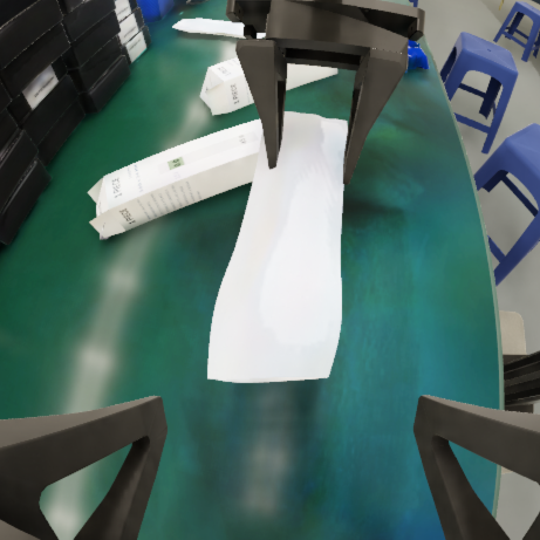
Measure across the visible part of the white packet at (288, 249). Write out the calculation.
True span: about 5.2 cm
Opposite edges: (236, 243), (340, 256)
Span in the image = sqrt((340 - 236)^2 + (256 - 243)^2) = 105 px
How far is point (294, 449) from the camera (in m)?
0.206
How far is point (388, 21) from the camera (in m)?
0.141
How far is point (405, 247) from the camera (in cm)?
28.0
